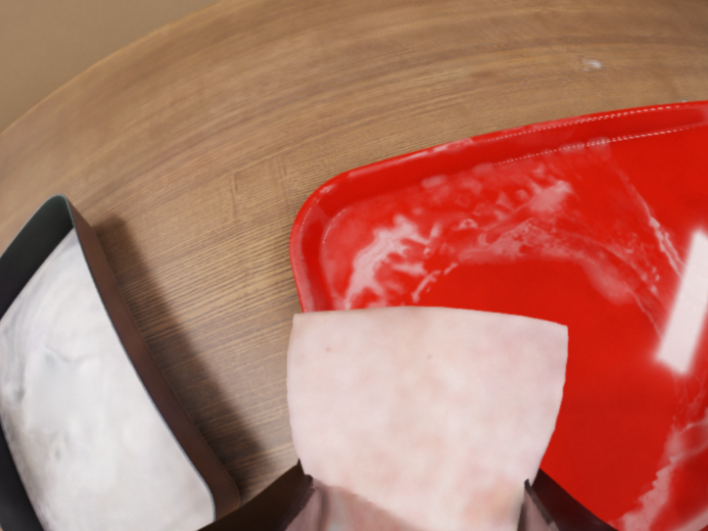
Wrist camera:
### Which side would I find the rectangular pan at (94, 494) on relative to my fingers, left or right?
left

### How far is the rectangular pan at (94, 494) in front of your fingers, counting only the gripper's forward direction? Report lengths in centimeters. Digits only.
5.2

